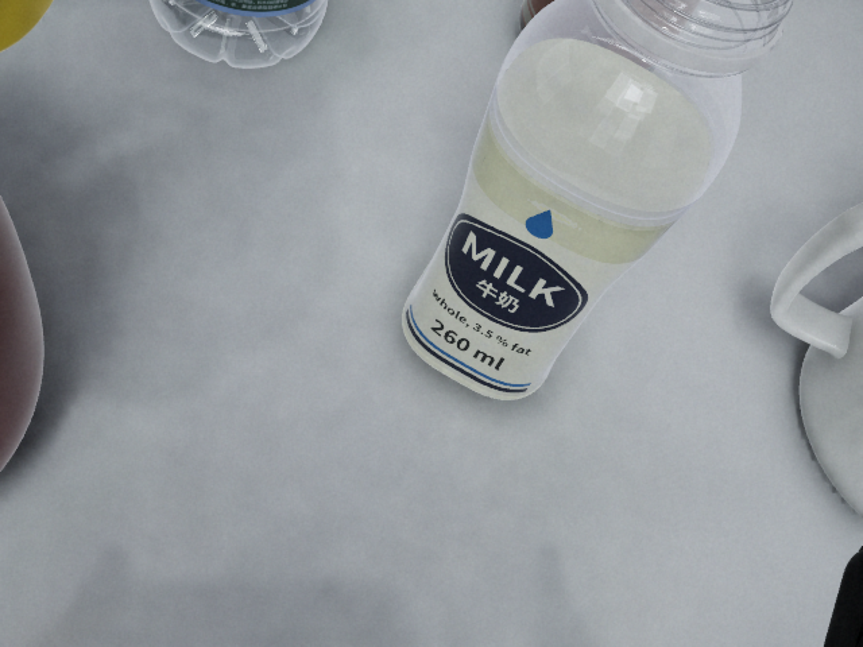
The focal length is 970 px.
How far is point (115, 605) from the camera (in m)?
0.232
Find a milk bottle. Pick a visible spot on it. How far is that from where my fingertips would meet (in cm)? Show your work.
Where the fingertips would meet: at (363, 603), depth ≈ 10.3 cm
Milk bottle: at (580, 120), depth ≈ 19.6 cm
Forward = object depth − fingertip depth = 19.6 − 10.3 = 9.3 cm
Right of the fingertips ≈ 3.8 cm
Down from the fingertips ≈ -7.1 cm
Distance = √(forward² + right² + down²) = √(9.3² + 3.8² + (-7.1)²) = 12.3 cm
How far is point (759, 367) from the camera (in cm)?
32.5
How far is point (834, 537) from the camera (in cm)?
29.8
